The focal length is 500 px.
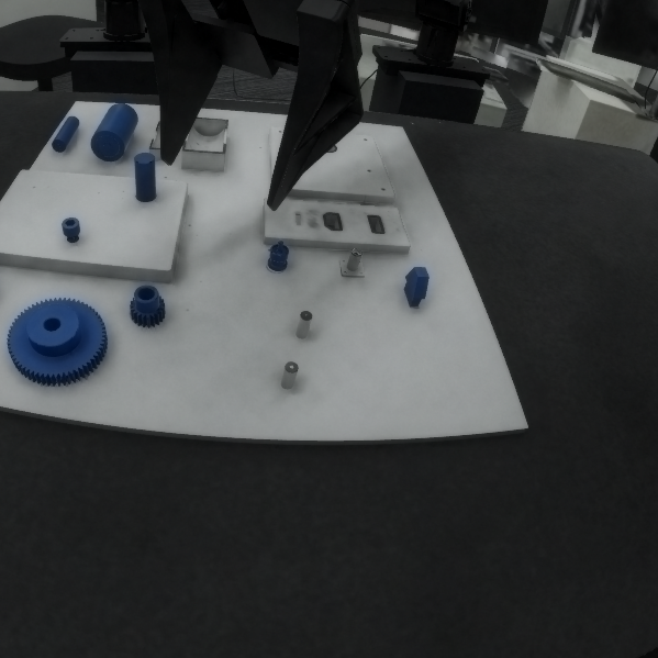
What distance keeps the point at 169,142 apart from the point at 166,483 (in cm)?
19.9

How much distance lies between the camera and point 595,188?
1.814 ft

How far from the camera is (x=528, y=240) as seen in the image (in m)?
0.45

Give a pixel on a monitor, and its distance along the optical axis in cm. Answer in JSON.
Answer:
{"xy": [634, 28], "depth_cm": 130.0}

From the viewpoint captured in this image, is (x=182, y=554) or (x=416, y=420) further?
(x=416, y=420)

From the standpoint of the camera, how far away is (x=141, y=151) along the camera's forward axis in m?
0.42

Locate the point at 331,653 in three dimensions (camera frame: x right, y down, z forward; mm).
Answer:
(8, 159, 211)

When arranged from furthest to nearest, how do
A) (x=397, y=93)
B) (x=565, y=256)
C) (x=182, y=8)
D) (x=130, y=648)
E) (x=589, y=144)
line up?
(x=397, y=93) > (x=589, y=144) > (x=565, y=256) > (x=182, y=8) > (x=130, y=648)

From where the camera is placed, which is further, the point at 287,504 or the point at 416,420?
the point at 416,420

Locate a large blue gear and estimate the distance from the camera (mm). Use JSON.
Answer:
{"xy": [63, 332], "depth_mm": 259}

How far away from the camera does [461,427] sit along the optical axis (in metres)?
0.30

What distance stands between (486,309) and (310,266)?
0.465 ft

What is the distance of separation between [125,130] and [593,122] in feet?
5.38

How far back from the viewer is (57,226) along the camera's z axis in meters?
0.32

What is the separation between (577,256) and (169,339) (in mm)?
380

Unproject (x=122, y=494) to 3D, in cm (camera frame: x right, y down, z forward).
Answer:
(-10.2, 9.2, 23.8)

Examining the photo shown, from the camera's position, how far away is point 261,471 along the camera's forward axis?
0.872 feet

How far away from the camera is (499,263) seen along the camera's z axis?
42.0 centimetres

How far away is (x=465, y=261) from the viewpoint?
15.86 inches
